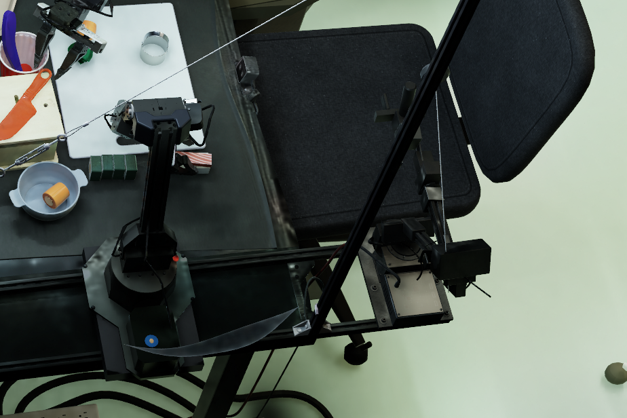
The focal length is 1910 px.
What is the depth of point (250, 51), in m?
4.183
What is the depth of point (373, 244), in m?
3.686
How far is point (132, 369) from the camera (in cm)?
351.5
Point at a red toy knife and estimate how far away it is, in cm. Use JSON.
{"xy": [22, 112], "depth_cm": 367.9}
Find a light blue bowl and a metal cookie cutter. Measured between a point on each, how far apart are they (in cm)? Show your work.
Light blue bowl: pixel (39, 178), depth ≈ 373.0 cm
Metal cookie cutter: pixel (155, 36), depth ≈ 393.9 cm
Difference in the image plane ≈ 36.0 cm
Depth difference = 393.9 - 373.0 = 20.9 cm
Total distance = sqrt(difference in the image plane^2 + depth difference^2) = sqrt(36.0^2 + 20.9^2) = 41.6 cm
